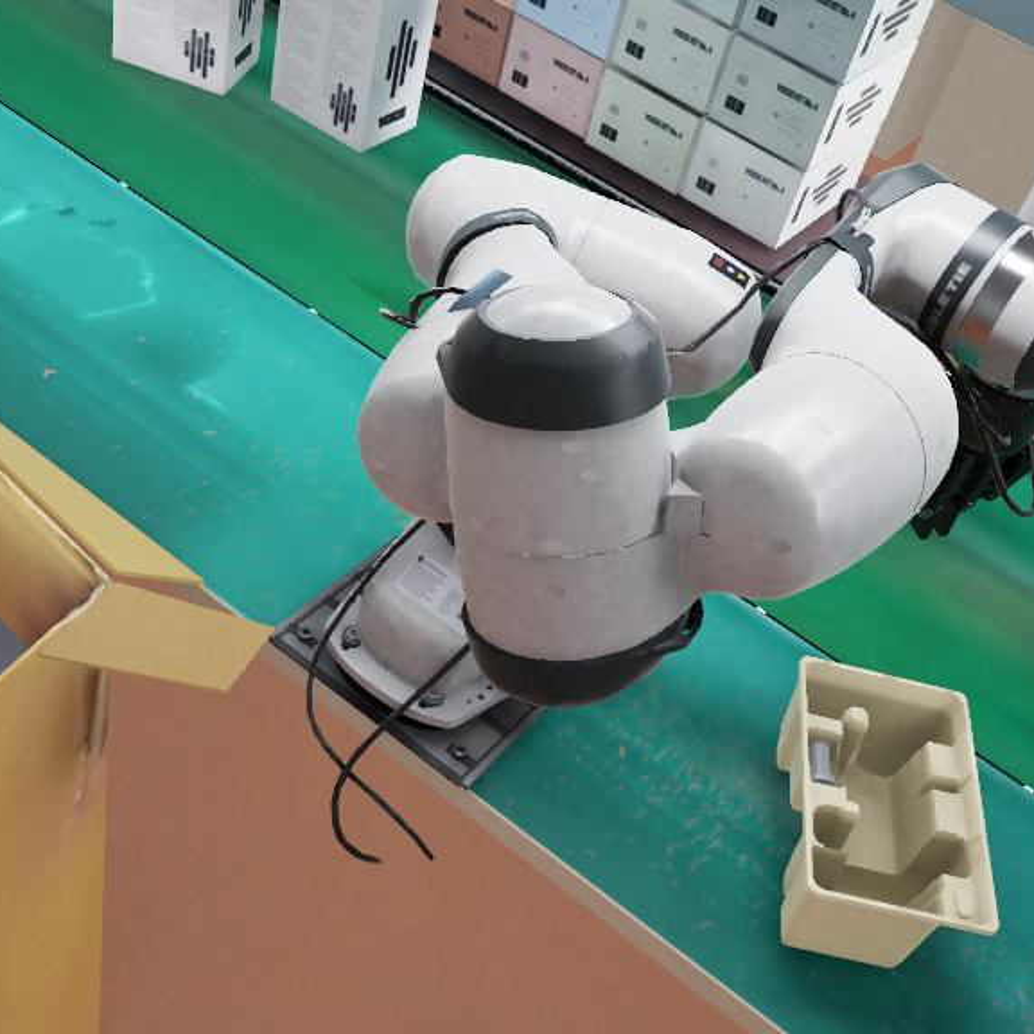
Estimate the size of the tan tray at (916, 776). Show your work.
Actual size ≈ 22.9 cm
Edge pixels: (884, 675), (890, 967)
Size in pixels = √((890 − 884)² + (967 − 675)²) = 292 px
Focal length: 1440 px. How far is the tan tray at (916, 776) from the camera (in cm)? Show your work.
Depth = focal length × actual size ÷ size in pixels = 1440 × 22.9 ÷ 292 = 112.9 cm
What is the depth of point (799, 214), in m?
1.78
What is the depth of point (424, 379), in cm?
74.3
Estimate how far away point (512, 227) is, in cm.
90.6
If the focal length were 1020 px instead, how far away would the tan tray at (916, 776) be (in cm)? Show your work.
Depth = focal length × actual size ÷ size in pixels = 1020 × 22.9 ÷ 292 = 80.0 cm
